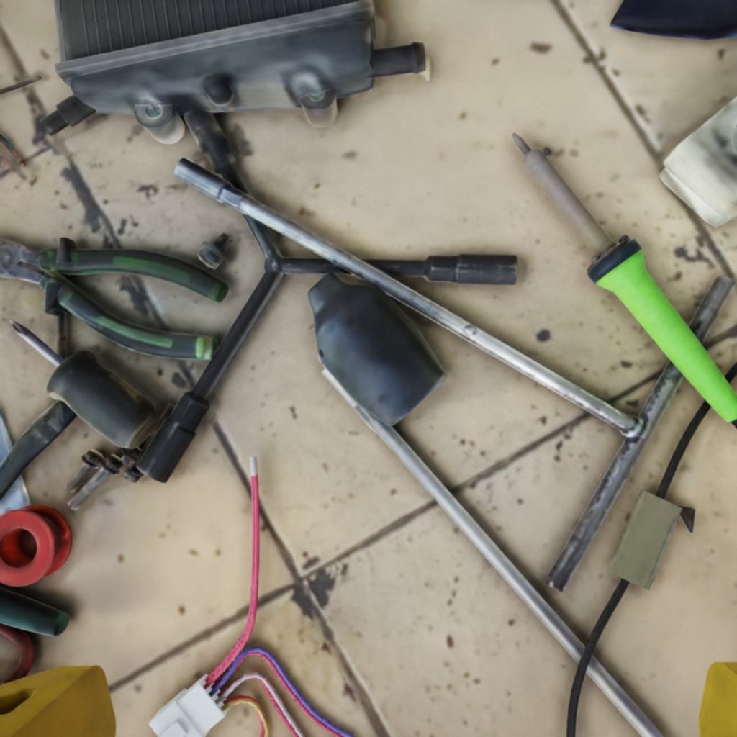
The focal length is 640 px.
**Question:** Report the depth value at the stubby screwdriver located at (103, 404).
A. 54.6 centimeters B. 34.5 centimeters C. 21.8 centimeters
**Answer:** B

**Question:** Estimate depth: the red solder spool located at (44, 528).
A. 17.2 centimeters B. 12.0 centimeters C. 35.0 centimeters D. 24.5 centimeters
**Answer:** C

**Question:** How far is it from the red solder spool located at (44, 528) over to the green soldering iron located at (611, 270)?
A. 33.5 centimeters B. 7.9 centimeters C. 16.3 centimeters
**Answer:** A

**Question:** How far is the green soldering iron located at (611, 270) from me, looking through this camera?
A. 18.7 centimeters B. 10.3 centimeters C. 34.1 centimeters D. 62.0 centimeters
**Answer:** C

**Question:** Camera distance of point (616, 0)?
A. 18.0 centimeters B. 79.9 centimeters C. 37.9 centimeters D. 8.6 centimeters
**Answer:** C

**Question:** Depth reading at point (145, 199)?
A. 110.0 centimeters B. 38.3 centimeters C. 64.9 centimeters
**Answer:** B

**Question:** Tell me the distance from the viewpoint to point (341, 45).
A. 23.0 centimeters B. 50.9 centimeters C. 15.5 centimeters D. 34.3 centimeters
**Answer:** D

